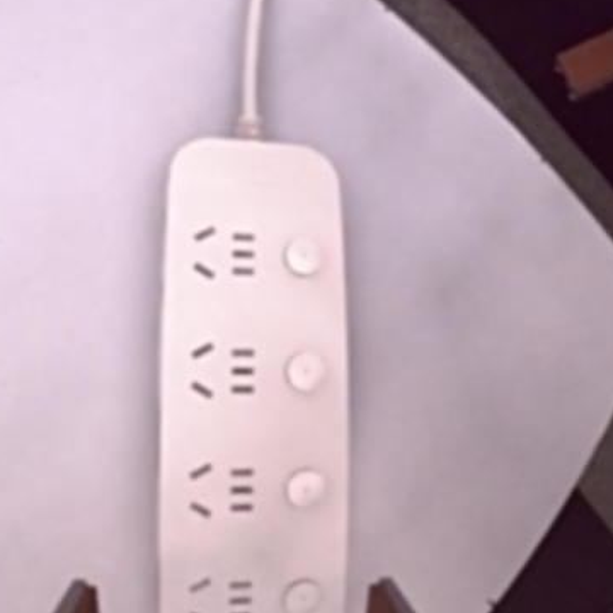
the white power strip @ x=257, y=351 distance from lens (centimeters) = 18.9
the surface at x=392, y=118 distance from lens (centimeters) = 26.0
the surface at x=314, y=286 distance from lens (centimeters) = 19.9
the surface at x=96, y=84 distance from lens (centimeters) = 21.7
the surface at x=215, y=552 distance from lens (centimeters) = 17.3
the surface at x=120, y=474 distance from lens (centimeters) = 19.6
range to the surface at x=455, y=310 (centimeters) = 25.2
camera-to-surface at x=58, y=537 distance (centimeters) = 18.4
